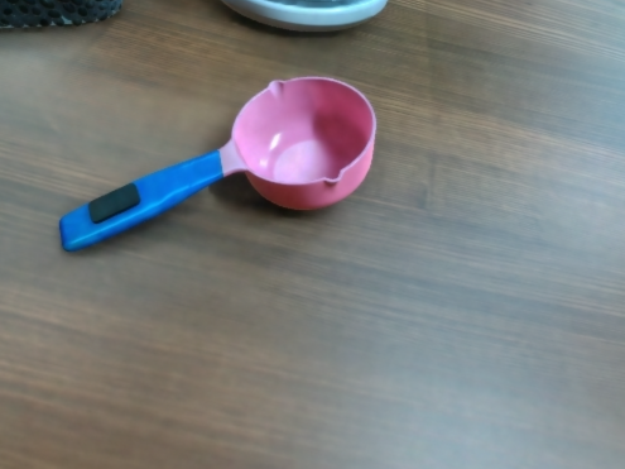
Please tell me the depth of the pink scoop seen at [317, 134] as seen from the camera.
It's about 262 millimeters away.
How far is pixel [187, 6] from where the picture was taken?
Looks like 342 millimeters.
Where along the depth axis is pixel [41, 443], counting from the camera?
Estimated at 163 millimeters.
